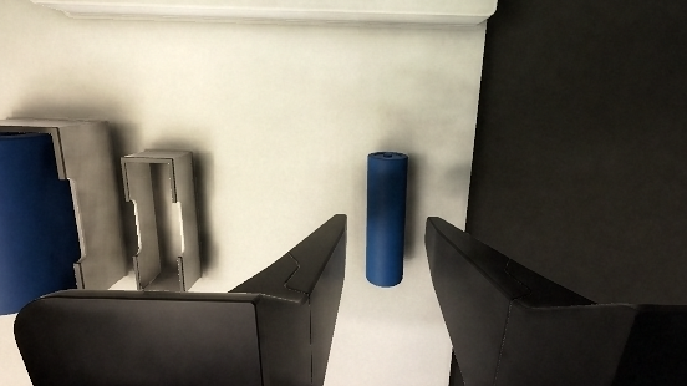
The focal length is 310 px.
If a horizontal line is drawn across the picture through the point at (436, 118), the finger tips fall below it.
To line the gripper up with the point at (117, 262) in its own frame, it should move 0.108 meters left and 0.022 meters down.
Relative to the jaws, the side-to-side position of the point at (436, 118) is 0.020 meters right.
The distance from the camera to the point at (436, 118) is 0.120 meters.
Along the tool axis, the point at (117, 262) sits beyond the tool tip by 0.011 meters.
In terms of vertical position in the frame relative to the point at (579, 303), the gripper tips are further up.
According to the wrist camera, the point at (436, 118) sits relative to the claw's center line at 0.035 meters up.
